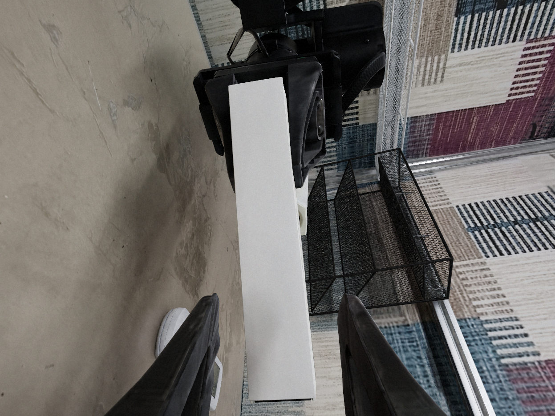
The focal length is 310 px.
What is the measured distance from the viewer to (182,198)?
0.392 meters

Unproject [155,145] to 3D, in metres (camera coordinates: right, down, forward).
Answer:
(-0.137, -0.070, 0.343)

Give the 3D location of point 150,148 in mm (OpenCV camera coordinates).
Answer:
(-138, -65, 331)

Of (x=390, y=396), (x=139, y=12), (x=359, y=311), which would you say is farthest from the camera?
(x=139, y=12)

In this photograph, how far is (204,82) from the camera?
0.710ft

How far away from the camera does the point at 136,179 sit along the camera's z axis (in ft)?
0.976

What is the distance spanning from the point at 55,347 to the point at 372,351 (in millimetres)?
202

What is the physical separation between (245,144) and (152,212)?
205 mm

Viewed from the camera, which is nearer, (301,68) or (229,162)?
(229,162)

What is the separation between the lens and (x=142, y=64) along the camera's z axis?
340 mm

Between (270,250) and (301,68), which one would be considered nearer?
(270,250)

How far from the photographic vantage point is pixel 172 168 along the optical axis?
377 mm

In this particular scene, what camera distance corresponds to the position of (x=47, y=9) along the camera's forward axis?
219 mm

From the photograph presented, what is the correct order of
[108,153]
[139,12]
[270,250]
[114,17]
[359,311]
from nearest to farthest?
[359,311]
[270,250]
[108,153]
[114,17]
[139,12]

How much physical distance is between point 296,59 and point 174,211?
238mm

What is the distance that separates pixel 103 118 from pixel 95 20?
89 mm

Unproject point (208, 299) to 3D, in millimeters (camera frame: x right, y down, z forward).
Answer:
(-22, 29, 97)

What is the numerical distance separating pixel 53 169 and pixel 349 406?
8.75 inches

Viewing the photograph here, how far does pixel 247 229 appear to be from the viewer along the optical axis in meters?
0.144

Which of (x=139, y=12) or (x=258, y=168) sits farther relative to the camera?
(x=139, y=12)

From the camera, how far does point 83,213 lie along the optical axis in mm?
225

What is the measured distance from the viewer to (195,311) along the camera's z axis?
0.091m

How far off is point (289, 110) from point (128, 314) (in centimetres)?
21.4
